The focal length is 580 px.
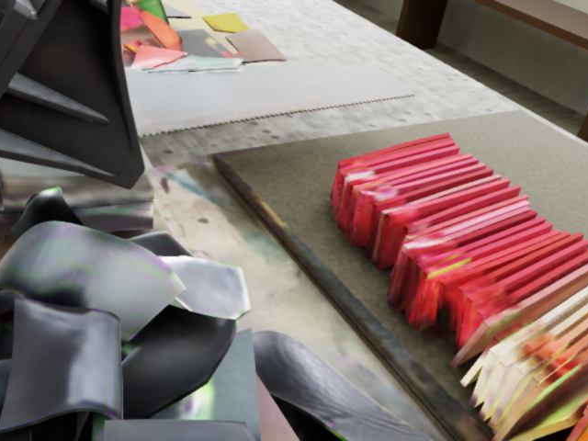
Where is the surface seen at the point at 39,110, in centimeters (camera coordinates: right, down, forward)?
(-9.3, -4.0, 20.8)

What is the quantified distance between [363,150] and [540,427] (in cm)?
24.9

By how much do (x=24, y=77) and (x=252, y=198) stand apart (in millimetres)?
181

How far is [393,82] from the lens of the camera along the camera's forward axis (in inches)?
17.11

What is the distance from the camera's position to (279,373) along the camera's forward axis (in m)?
0.252

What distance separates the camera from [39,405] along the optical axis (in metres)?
0.157

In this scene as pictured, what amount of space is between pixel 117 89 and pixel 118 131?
20 millimetres

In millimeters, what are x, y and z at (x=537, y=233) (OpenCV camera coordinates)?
(128, 7, 309)

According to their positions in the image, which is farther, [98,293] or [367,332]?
[367,332]

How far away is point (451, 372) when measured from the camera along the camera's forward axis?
10.67 inches

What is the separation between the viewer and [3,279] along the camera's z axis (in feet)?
0.654

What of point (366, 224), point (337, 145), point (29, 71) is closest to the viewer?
point (29, 71)

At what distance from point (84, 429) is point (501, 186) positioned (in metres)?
0.267

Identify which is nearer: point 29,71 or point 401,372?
point 29,71

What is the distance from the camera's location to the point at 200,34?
0.527 metres

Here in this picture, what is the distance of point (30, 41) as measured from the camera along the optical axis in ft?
0.578

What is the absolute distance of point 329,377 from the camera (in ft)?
0.838
